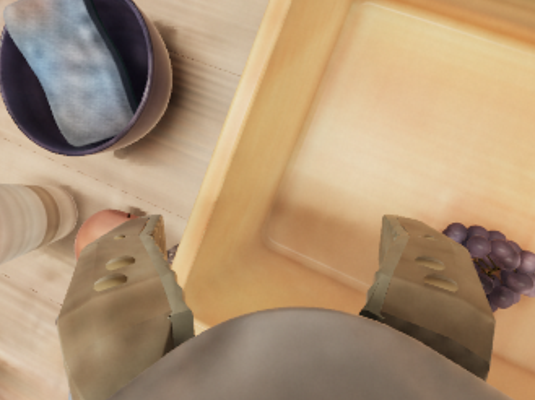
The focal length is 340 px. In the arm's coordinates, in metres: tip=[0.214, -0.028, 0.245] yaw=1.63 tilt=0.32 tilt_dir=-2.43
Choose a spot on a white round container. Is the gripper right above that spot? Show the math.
White round container: pixel (12, 226)
Spot straight below the gripper: (309, 192)
Error right in the image ≈ -0.240 m
Error up in the image ≈ -0.027 m
Image right, in the arm's axes = (cos(yaw), sin(yaw)) = (cos(1.63), sin(1.63)) = (-0.059, 0.998)
Image up, in the arm's axes = (-sin(yaw), cos(yaw)) = (-0.998, -0.059)
Move = error right · image right + error up · image up = -0.240 · (-0.059, 0.998) + (-0.027) · (-0.998, -0.059) = (0.041, -0.238) m
New position = tip + move = (0.214, -0.028) + (0.041, -0.238) = (0.255, -0.266) m
Distance to move = √(0.041² + (-0.238)²) = 0.242 m
Lined up (within 0.02 m)? 0.242 ≥ 0.02, so no
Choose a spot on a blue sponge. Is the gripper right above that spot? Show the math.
Blue sponge: pixel (80, 96)
Spot straight below the gripper: (309, 192)
Error right in the image ≈ -0.185 m
Error up in the image ≈ 0.081 m
Image right, in the arm's axes = (cos(yaw), sin(yaw)) = (cos(1.63), sin(1.63)) = (-0.059, 0.998)
Image up, in the arm's axes = (-sin(yaw), cos(yaw)) = (-0.998, -0.059)
Move = error right · image right + error up · image up = -0.185 · (-0.059, 0.998) + 0.081 · (-0.998, -0.059) = (-0.070, -0.189) m
New position = tip + move = (0.214, -0.028) + (-0.070, -0.189) = (0.144, -0.217) m
Distance to move = √((-0.070)² + (-0.189)²) = 0.202 m
Lined up (within 0.02 m)? 0.202 ≥ 0.02, so no
